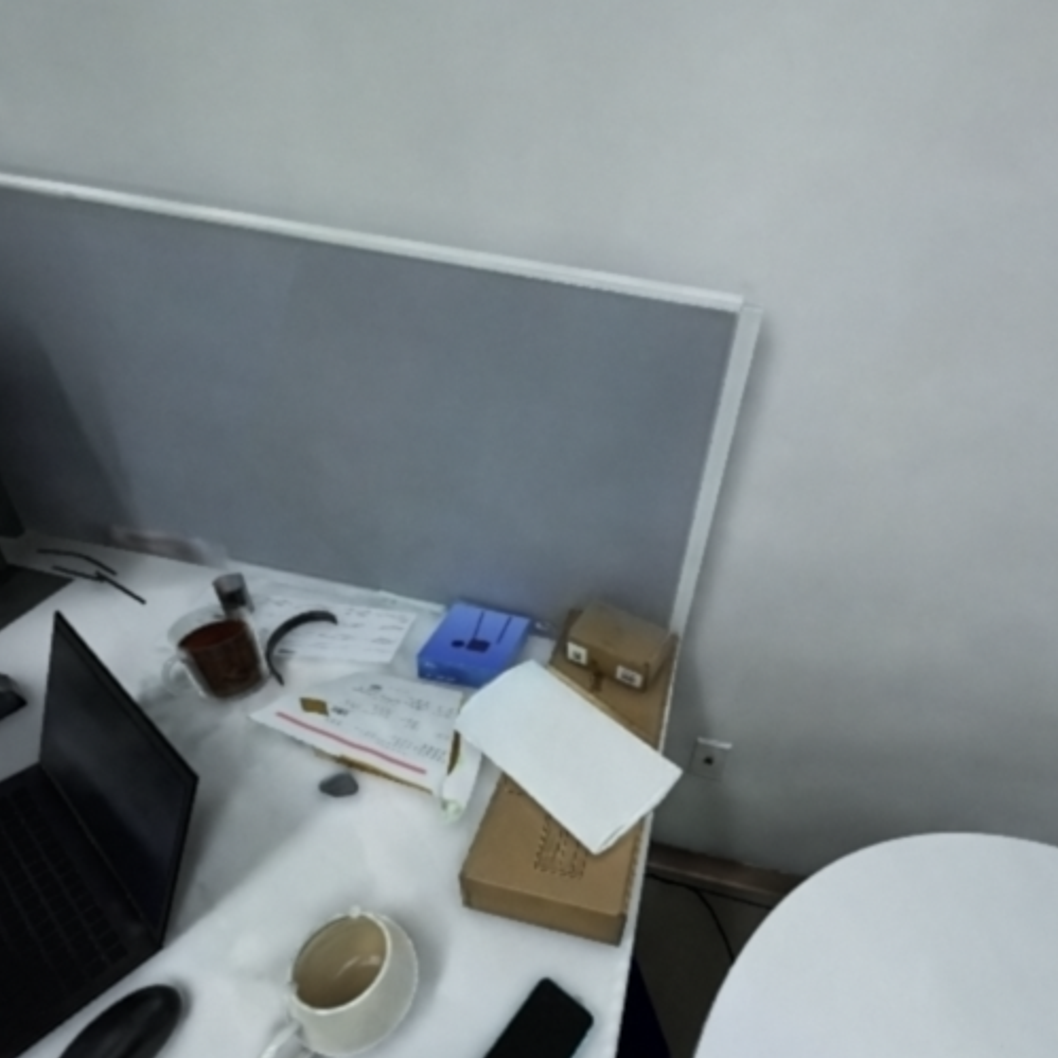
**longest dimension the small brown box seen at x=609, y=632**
13.6 centimeters

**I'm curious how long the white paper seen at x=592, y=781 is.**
27.2 centimeters

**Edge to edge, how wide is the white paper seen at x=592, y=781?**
14.2 centimeters

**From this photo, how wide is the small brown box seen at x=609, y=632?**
9.6 centimeters

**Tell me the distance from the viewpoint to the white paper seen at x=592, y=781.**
70.1 centimeters

